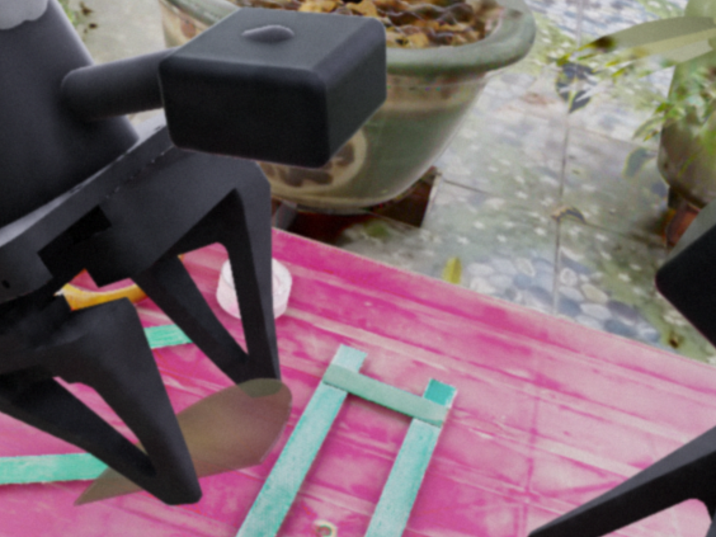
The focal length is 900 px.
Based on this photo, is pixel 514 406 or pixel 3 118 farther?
pixel 514 406

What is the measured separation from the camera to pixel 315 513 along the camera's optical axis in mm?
398

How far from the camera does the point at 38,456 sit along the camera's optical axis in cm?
38.6

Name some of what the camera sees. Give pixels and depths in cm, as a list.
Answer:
- green strip (0, 471): 37.5 cm

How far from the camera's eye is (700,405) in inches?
20.53

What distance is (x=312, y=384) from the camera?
46.5 cm

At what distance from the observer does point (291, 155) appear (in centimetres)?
20.3

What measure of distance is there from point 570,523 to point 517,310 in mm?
285

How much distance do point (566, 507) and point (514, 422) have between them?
5.6cm

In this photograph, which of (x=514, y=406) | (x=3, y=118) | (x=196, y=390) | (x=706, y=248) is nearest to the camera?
(x=706, y=248)

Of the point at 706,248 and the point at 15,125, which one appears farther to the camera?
the point at 15,125

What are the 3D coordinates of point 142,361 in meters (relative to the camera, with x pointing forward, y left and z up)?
(0.242, 0.059, -0.025)

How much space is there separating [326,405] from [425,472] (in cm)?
6.0

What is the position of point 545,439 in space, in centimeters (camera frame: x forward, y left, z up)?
(47.0, -9.7, -8.9)

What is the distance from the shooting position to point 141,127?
0.967 ft

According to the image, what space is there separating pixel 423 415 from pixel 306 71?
0.293 m

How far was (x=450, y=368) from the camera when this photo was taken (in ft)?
1.636

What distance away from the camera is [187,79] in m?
0.204
